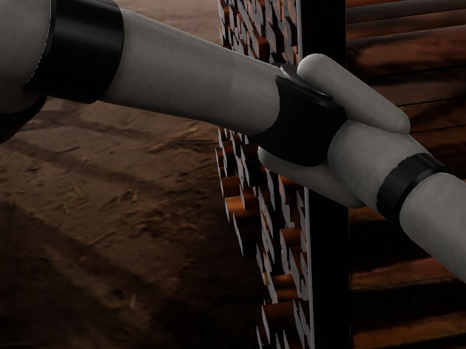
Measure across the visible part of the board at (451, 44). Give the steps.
Real span ≈ 6.3 cm
Edges: (449, 26), (454, 68)
Span in the image = √((454 − 449)² + (68 − 26)²) = 42 px
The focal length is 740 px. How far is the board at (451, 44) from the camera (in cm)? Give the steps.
Depth = focal length × real span / span in the image = 740 × 6.3 / 42 = 111.0 cm
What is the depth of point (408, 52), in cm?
101.1
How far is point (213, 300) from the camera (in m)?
2.182
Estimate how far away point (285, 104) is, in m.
0.633
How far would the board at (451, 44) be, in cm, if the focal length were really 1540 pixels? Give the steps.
Depth = focal length × real span / span in the image = 1540 × 6.3 / 42 = 231.0 cm
